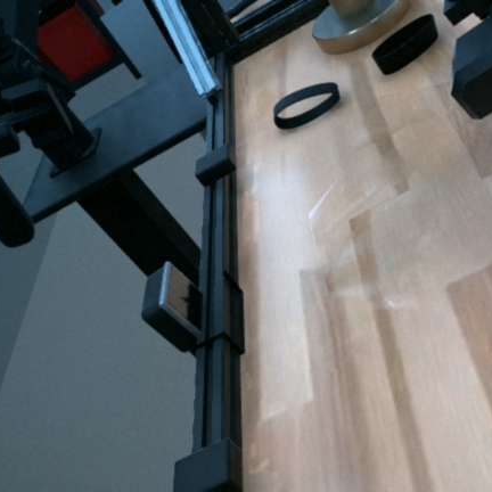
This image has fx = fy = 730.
> 2.5 inches of clearance, enough for the wide black rubber band at (297,121)? Format: JSON
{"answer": true}
> Work out how long the dark ring at (388,50) is. In inches, please. Format: JSON
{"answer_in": 2.4}
> Along its longest axis, how long is the wide black rubber band at (297,121)? In inches, please. Format: JSON
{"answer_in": 2.4}
> Tell me the distance from the viewpoint to the wide black rubber band at (297,121). In inches, please. Format: JSON
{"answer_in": 24.9}
